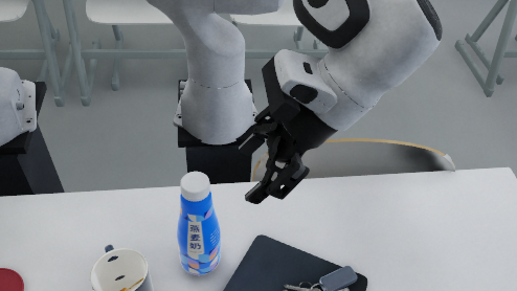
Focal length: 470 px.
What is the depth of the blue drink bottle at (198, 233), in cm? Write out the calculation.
True size ≈ 6.7 cm
Edge pixels: (176, 233), (220, 233)
Apparent size = 220 - 176 = 44 px
Distance from the camera = focal length × true size / apparent size = 470 × 6.7 / 44 = 71.6 cm
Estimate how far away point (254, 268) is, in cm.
80.8
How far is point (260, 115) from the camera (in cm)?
69.6
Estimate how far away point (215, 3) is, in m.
0.778
